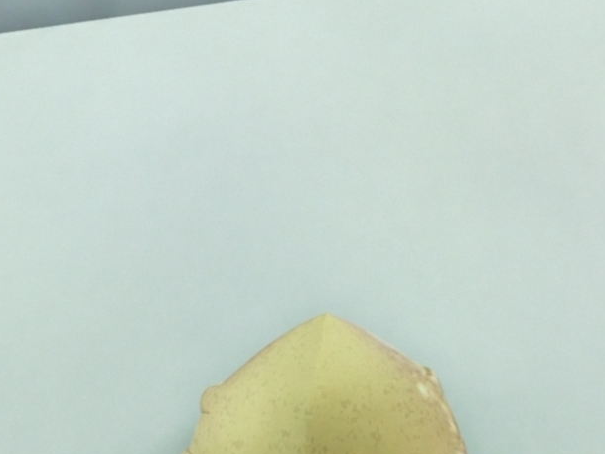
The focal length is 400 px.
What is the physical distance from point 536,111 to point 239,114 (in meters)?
0.171

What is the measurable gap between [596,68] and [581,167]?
0.288ft

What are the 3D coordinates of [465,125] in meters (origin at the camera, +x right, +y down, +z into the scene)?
(0.093, -0.057, 0.221)

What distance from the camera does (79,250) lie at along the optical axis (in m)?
0.188

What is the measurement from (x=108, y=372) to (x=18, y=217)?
88mm

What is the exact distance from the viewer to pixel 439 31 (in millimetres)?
261

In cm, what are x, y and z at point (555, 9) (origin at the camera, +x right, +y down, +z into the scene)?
(18.1, -15.4, 27.3)

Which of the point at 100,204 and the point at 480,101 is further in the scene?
the point at 480,101

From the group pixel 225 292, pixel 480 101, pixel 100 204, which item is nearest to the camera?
pixel 225 292

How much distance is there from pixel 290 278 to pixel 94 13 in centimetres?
21.4

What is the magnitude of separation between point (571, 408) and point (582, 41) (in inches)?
9.41

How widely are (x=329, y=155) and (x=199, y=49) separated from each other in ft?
0.363

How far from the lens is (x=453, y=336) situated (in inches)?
6.43

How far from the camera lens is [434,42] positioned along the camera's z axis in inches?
10.07

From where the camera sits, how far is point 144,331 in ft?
0.555

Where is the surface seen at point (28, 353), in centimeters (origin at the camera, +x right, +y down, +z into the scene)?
(-10.5, 4.9, 16.7)

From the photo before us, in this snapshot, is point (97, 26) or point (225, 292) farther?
point (97, 26)

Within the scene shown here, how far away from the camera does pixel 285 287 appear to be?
6.95 inches

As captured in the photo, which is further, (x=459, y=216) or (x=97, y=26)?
(x=97, y=26)

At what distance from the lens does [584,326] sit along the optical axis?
0.536 ft

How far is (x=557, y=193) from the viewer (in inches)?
7.77

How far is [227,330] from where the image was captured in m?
0.168

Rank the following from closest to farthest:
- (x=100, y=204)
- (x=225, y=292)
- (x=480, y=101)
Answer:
1. (x=225, y=292)
2. (x=100, y=204)
3. (x=480, y=101)
